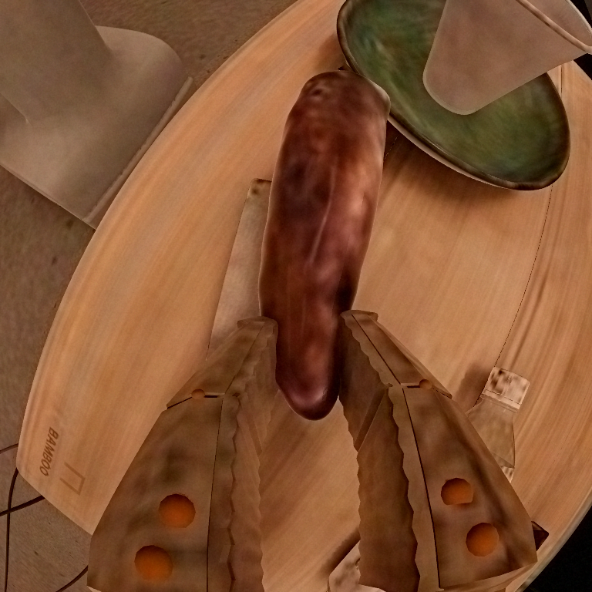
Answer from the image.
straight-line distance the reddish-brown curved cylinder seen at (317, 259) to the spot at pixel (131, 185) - 16.2 centimeters
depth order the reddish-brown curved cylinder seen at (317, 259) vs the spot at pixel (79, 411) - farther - the spot at pixel (79, 411)
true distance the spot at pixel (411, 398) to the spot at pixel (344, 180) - 6.7 centimeters
